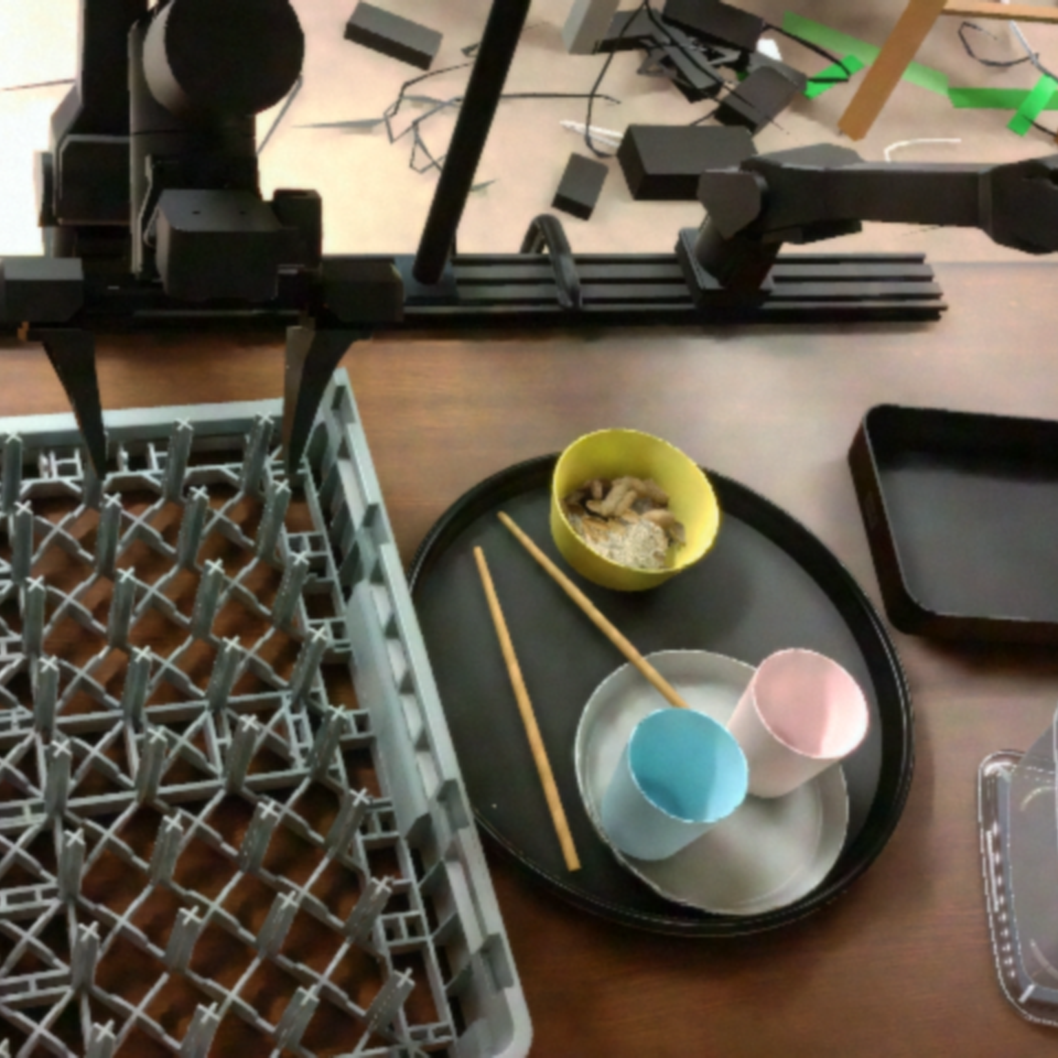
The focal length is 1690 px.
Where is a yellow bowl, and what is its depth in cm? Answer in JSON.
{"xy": [640, 450], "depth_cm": 120.8}
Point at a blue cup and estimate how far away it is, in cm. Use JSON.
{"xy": [688, 752], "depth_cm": 106.0}
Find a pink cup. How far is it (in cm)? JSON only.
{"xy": [787, 717], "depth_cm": 112.3}
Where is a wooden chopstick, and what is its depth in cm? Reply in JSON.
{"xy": [508, 644], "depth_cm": 112.6}
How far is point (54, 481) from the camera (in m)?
1.109
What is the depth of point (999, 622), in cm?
119.4
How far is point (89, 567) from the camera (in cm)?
110.2
